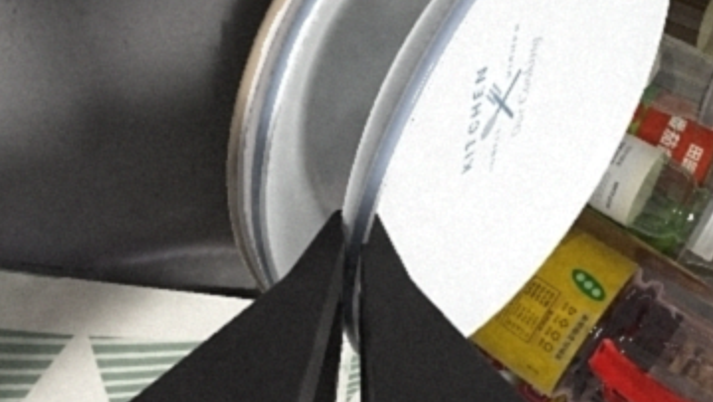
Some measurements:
Tell me how much farther the gripper must advance to line up with the large bottle at pixel column 601, row 325. (Unit: cm) Answer in a sentence.
The fingertips would draw level with the large bottle at pixel column 601, row 325 after a forward move of 7.9 centimetres.

Left or right: which way must the jaws travel to line up with the large bottle at pixel column 601, row 325? Answer in a sentence.
In this image, the large bottle at pixel column 601, row 325 sits on the gripper's right.

